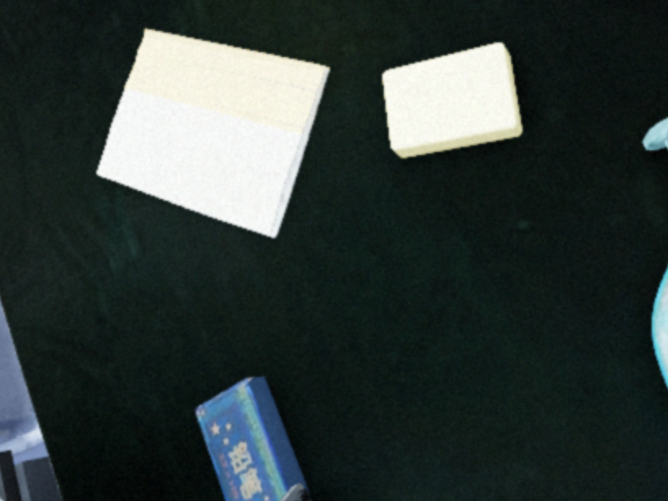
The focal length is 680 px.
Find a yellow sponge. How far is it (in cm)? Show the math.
Location: (446, 93)
Opposite edges: (387, 112), (515, 88)
Span in the image = sqrt((515 - 387)^2 + (112 - 88)^2) = 130 px
Real span: about 10.0 cm
Depth = focal length * real span / span in the image = 680 * 10.0 / 130 = 52.3 cm
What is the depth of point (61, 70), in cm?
71.3
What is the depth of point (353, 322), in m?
0.537
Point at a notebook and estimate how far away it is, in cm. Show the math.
Location: (195, 95)
Opposite edges: (186, 207), (236, 47)
Span in the image = sqrt((236 - 186)^2 + (207 - 47)^2) = 168 px
Real span: about 15.3 cm
Depth = focal length * real span / span in the image = 680 * 15.3 / 168 = 61.9 cm
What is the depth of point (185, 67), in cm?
64.2
